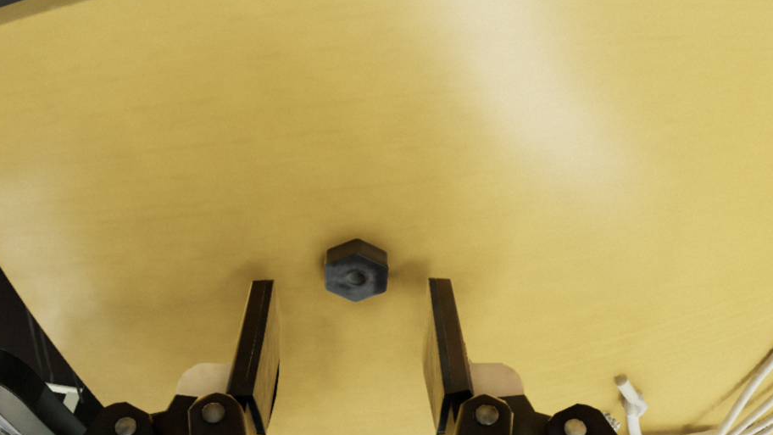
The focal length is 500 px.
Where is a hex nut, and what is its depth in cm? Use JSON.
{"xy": [355, 276], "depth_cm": 14.2}
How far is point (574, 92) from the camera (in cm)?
11.4
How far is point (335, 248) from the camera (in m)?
0.138
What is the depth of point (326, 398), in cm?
18.3
